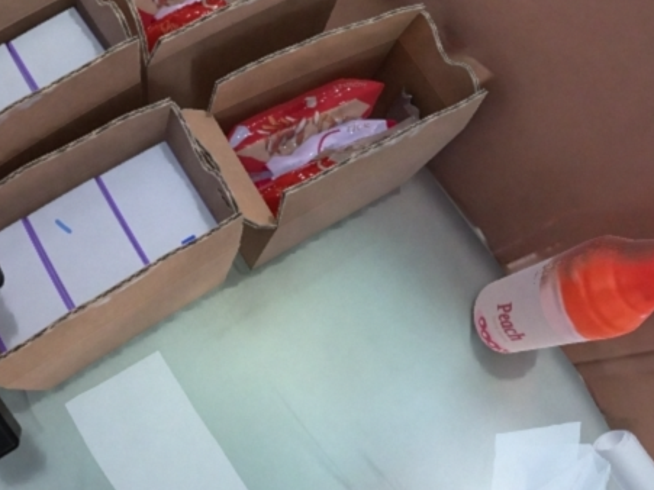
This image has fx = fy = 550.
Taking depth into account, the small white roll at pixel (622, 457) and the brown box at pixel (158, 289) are 528 mm apart.
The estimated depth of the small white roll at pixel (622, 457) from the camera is 539 mm.
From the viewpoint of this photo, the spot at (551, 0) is 365 mm away.
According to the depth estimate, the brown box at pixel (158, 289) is 362 mm from the camera.
